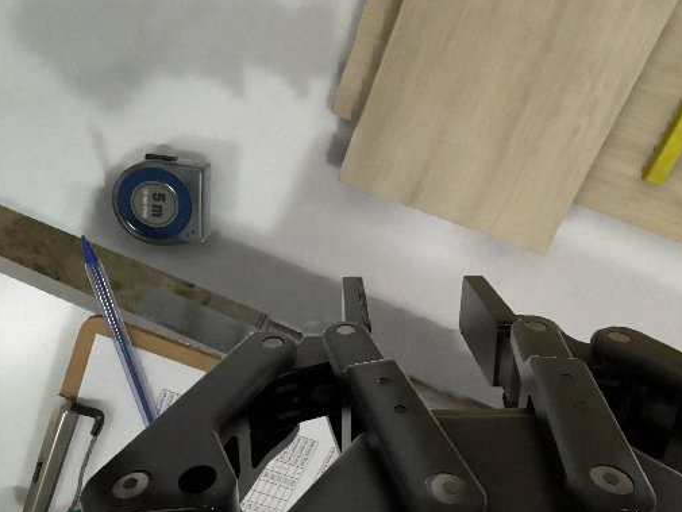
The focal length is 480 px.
What's the distance from my viewpoint to the yellow straightedge bar @ (x=663, y=162)? I need it in millimetres. -> 361
Compute the depth of the spot at pixel (x=608, y=450) in camera coordinates. I need it in millimetres. -> 77
What's the depth to the blue pen @ (x=100, y=276)? I need it in millimetres. -> 244
Please tell me whether the spot at pixel (x=20, y=387) or the spot at pixel (x=444, y=480) is farther from the camera. -> spot at pixel (x=20, y=387)
Taking 60 millimeters as the threshold, is the spot at pixel (x=554, y=465) beyond it from the camera? (yes/no) -> Yes.
I'd like to know the distance between the blue pen @ (x=100, y=276) and the yellow straightedge bar @ (x=663, y=162). I need it in millimetres. -> 389
